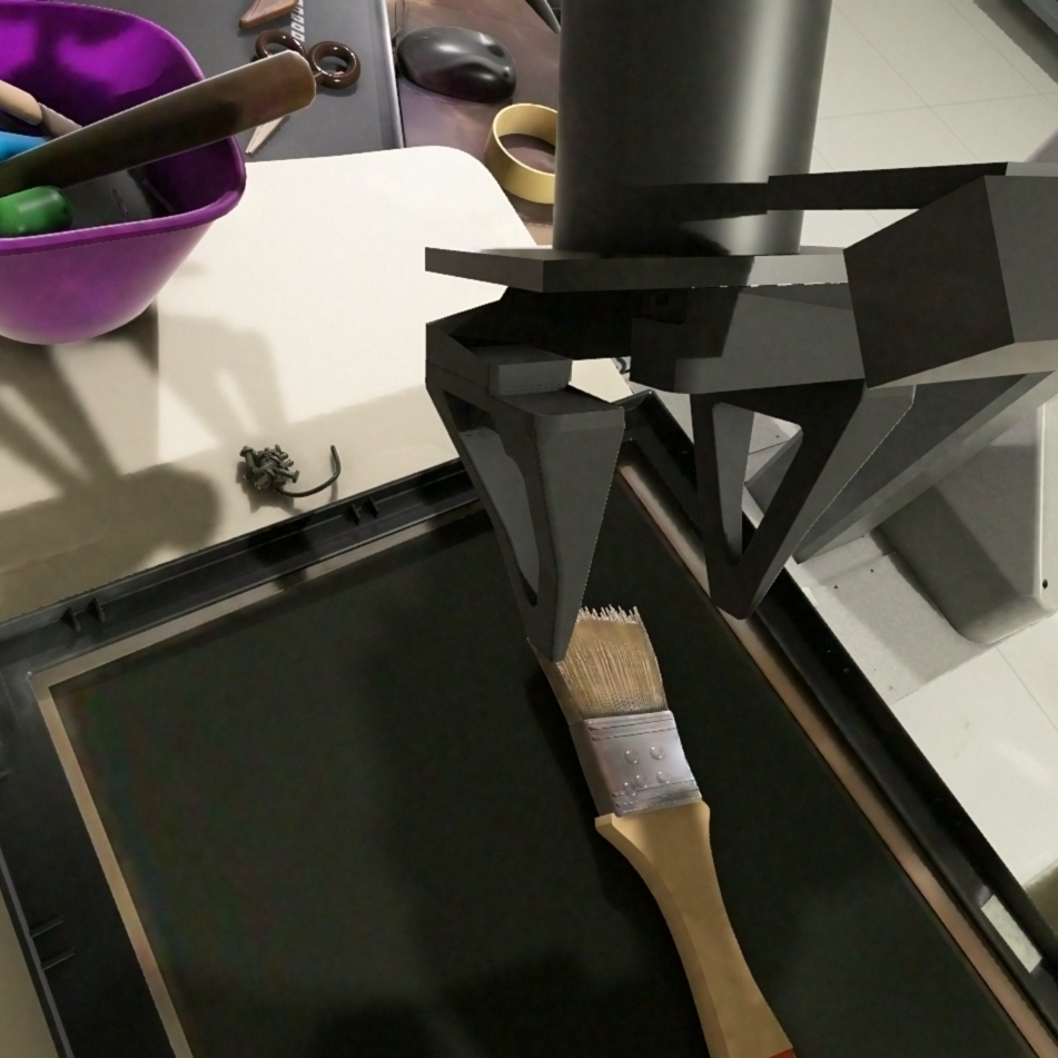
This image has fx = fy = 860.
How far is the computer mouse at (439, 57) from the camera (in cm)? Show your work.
Physical span ~ 10.0 cm
Edge pixels: (397, 47), (517, 77)
Apparent span = sqrt((517 - 397)**2 + (77 - 47)**2) = 124 px
Depth = focal length * physical span / apparent span = 860 * 10.0 / 124 = 69.4 cm
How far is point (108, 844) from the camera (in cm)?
23.2
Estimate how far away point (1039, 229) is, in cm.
11.2
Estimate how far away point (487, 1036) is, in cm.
23.4
